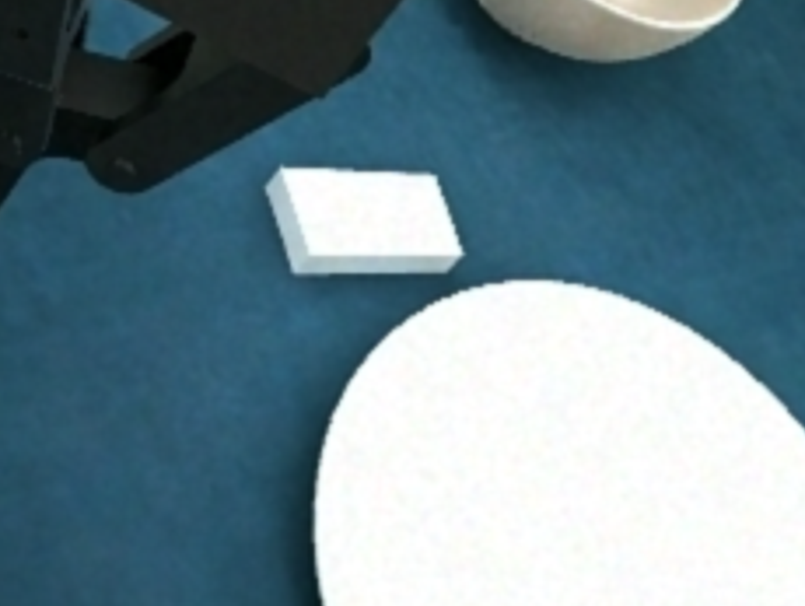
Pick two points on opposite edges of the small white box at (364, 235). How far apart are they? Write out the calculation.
Real size ≈ 3.3 cm
Endpoints: (364, 171), (364, 273)
Size in the image = 273 - 171 = 102 px
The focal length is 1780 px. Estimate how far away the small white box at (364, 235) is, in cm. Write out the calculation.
Depth = focal length × real size / size in the image = 1780 × 3.3 / 102 = 57.6 cm
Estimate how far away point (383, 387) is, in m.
0.510
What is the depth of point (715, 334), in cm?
61.8
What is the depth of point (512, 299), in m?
0.554
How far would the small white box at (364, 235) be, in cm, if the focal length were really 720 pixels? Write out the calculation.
Depth = focal length × real size / size in the image = 720 × 3.3 / 102 = 23.3 cm
